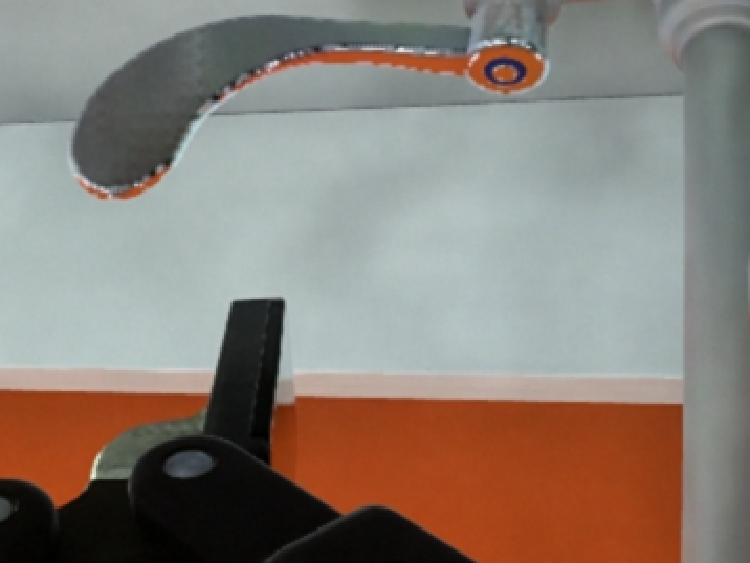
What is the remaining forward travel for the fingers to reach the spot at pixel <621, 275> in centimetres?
18.5 centimetres
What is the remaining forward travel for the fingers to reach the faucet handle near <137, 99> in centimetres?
13.8 centimetres
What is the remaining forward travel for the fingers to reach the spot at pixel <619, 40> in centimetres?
22.5 centimetres
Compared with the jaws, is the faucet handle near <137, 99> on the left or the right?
Left
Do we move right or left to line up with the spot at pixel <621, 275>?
Right
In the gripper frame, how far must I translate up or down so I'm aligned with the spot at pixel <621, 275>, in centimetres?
Down by 7.6 centimetres
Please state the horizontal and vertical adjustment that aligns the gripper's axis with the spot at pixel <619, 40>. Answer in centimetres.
Right by 5.1 centimetres; down by 1.5 centimetres
